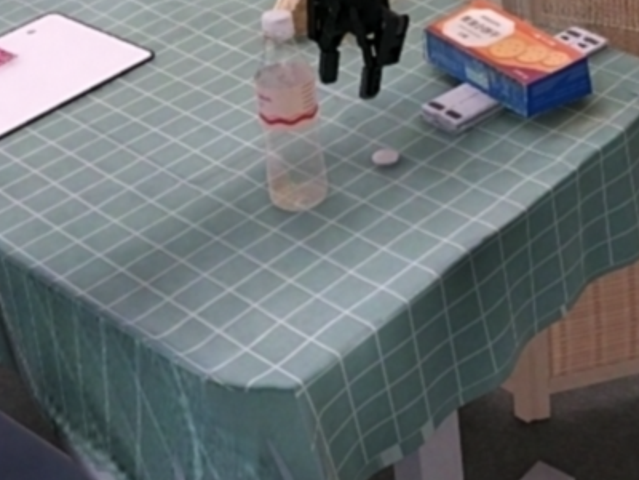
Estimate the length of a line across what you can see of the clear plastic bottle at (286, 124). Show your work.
Real size ≈ 6.2 cm
Opposite edges: (260, 128), (319, 120)
Size in pixels = √((319 - 260)² + (128 - 120)²) = 60 px
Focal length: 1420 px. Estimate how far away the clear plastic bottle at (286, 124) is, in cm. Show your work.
Distance from the camera = focal length · real size / size in pixels = 1420 · 6.2 / 60 = 146.7 cm
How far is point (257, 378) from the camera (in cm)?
130.6
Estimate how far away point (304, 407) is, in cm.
130.0
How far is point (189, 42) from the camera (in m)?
1.89
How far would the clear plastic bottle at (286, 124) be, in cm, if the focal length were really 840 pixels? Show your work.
Distance from the camera = focal length · real size / size in pixels = 840 · 6.2 / 60 = 86.8 cm
